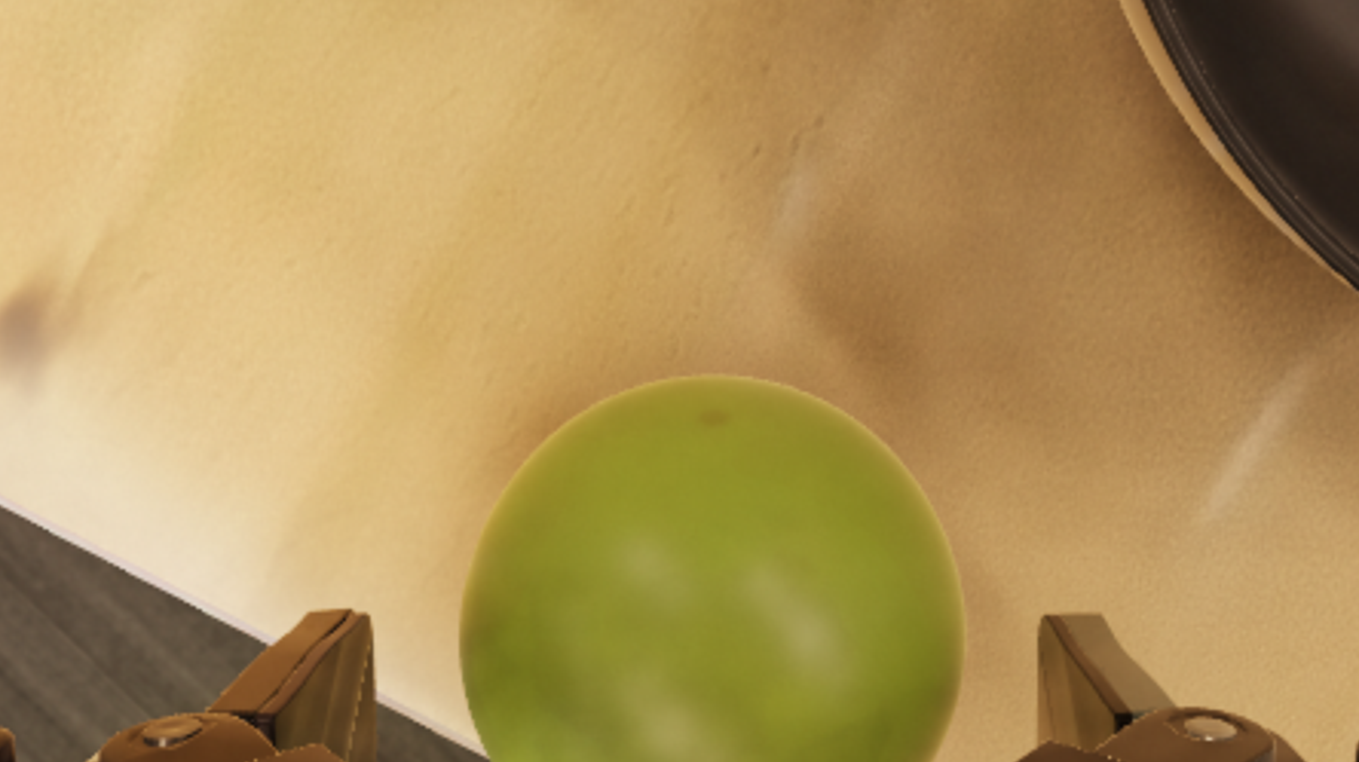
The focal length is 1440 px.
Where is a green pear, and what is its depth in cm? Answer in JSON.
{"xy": [714, 631], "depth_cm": 15.9}
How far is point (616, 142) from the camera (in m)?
0.22
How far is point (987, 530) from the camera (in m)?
0.23
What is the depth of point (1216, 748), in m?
0.13
